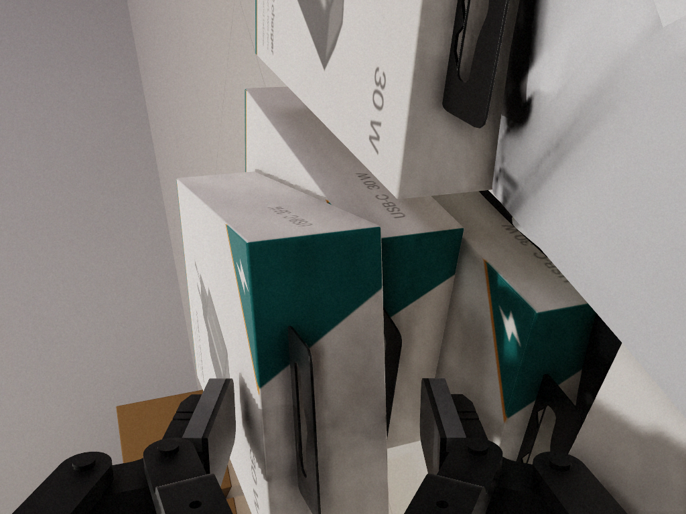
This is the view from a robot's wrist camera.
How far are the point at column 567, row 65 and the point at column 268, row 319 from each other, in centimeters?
9.5 centimeters

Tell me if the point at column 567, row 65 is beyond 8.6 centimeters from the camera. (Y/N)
Y

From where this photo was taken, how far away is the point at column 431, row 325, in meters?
0.229 meters

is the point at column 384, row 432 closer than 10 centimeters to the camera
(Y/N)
N

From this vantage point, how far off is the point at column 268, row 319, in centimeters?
17.3 centimeters

